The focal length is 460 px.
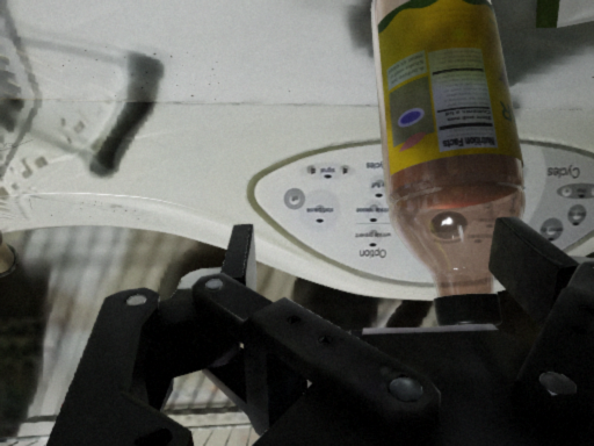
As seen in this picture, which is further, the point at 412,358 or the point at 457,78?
the point at 457,78

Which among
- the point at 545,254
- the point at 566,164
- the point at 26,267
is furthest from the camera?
the point at 26,267

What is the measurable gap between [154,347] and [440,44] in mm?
185

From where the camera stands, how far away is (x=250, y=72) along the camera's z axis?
1.098 feet

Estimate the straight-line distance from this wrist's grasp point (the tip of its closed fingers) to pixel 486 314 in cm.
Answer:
7.3

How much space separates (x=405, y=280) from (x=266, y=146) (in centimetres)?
17.5

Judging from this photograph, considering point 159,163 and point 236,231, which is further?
point 159,163

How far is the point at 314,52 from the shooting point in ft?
1.03

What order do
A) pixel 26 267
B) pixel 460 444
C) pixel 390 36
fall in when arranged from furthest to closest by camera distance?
pixel 26 267
pixel 390 36
pixel 460 444

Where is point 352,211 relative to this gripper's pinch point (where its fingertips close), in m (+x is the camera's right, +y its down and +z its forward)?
(0.022, -0.012, 0.228)

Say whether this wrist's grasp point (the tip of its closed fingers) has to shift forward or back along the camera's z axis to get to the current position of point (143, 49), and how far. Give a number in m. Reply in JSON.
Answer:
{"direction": "forward", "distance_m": 0.129}

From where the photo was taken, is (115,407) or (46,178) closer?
(115,407)

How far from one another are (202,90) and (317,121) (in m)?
0.10

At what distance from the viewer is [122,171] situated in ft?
1.23

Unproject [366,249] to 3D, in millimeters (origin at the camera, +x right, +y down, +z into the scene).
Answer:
(62, 23, 411)

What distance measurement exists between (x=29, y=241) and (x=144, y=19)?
1.766 feet

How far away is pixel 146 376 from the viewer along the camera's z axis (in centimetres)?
11.1

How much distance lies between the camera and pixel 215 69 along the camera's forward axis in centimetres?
32.9

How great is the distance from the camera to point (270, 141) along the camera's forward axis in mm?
384

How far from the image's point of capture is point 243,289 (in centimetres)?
11.2

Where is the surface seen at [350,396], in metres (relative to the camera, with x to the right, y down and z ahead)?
(0.009, 0.029, 0.077)

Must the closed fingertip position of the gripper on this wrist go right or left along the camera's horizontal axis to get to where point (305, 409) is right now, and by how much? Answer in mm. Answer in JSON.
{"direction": "left", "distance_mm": 25}

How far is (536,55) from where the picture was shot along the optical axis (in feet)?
1.07

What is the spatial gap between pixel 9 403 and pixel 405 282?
1.888 feet

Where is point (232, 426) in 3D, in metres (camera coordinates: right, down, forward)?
(-0.087, 0.274, 0.619)

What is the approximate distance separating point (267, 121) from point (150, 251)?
395mm

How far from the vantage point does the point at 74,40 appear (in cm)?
29.3
